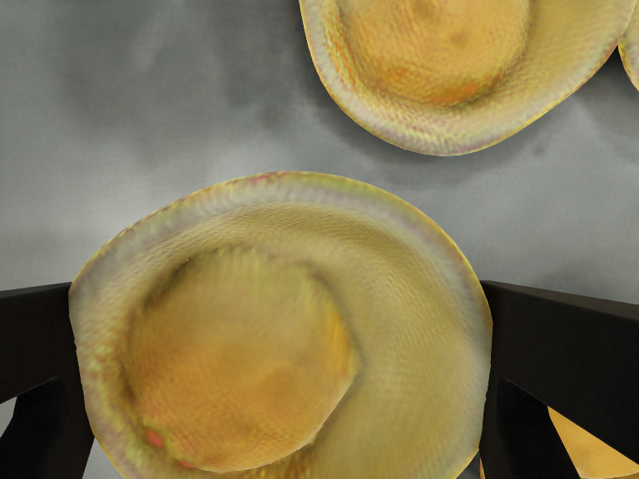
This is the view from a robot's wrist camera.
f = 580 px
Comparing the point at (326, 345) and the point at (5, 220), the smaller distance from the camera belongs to the point at (326, 345).
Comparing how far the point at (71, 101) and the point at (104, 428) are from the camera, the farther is the point at (71, 101).
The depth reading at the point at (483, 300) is 7 cm.
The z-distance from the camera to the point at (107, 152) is 12 cm.
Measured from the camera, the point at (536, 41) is 10 cm away.
